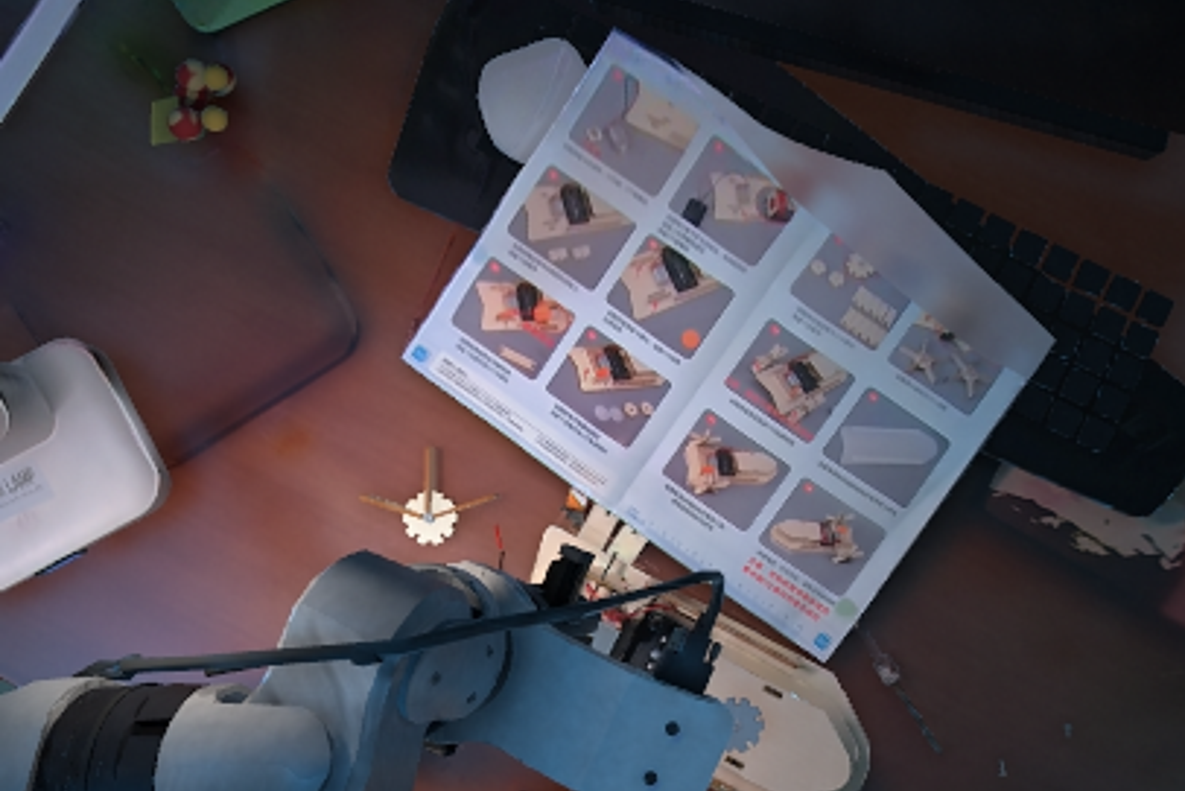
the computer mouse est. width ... 4.8 centimetres
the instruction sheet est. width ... 28.3 centimetres
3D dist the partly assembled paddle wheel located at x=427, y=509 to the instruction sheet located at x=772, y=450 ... 18.5 centimetres
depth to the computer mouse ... 62.8 centimetres
